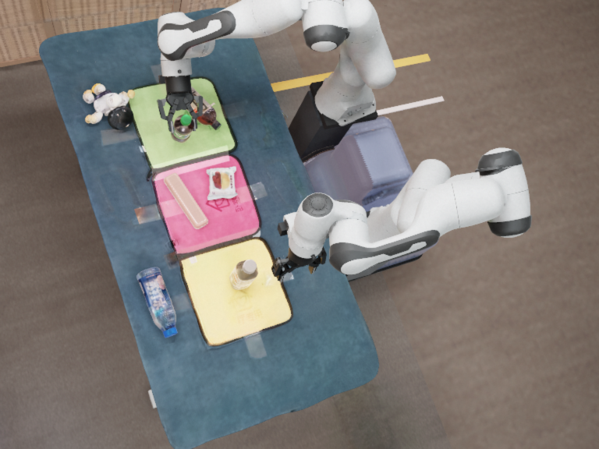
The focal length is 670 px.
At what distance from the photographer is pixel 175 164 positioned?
214.9 centimetres

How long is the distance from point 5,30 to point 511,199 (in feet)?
6.75

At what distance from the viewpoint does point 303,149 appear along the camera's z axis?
2535 mm

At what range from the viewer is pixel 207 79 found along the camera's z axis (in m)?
2.27

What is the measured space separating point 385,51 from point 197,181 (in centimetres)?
71.2

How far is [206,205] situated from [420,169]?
68.3cm

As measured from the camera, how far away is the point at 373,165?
7.558 feet

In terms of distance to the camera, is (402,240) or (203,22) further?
(203,22)

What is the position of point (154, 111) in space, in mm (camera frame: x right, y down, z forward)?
(-472, -368, 2189)

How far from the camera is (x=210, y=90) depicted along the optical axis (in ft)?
7.43

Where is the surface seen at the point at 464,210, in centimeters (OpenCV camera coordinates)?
(37.7, -3.1, 153.1)

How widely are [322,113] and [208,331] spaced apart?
0.85 metres

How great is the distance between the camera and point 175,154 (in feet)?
7.08

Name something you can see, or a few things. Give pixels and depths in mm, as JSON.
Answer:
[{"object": "water bottle", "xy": [161, 297], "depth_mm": 1941}, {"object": "pale yellow drink bottle", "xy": [244, 278], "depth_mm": 1940}, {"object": "long pink block", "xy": [173, 179], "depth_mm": 2104}, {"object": "yellow cloth", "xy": [223, 306], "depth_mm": 2043}, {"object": "pink cloth", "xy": [238, 217], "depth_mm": 2146}]

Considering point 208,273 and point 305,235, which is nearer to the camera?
point 305,235

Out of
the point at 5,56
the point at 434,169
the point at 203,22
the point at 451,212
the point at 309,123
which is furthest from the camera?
the point at 5,56

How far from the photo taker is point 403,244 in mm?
1536

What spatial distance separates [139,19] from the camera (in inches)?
109.20
